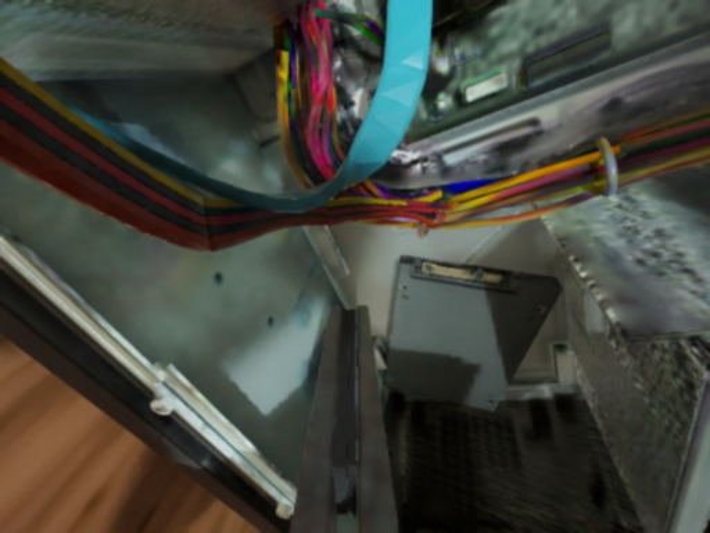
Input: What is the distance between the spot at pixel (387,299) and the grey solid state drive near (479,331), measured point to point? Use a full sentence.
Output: The straight-line distance between the spot at pixel (387,299) and the grey solid state drive near (479,331) is 5.0 centimeters.
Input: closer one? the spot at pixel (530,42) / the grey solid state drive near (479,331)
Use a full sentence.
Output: Between the spot at pixel (530,42) and the grey solid state drive near (479,331), the one that comes first in depth is the spot at pixel (530,42).
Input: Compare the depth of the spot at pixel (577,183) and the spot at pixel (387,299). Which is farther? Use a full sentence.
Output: For the spot at pixel (577,183) versus the spot at pixel (387,299), the deeper object is the spot at pixel (387,299).
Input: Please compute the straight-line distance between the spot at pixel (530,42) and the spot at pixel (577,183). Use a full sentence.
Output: The distance separating the spot at pixel (530,42) and the spot at pixel (577,183) is roughly 4.4 centimeters.
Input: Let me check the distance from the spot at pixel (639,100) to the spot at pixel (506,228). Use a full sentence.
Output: The spot at pixel (506,228) lies at a distance from the spot at pixel (639,100) of about 5.5 centimeters.
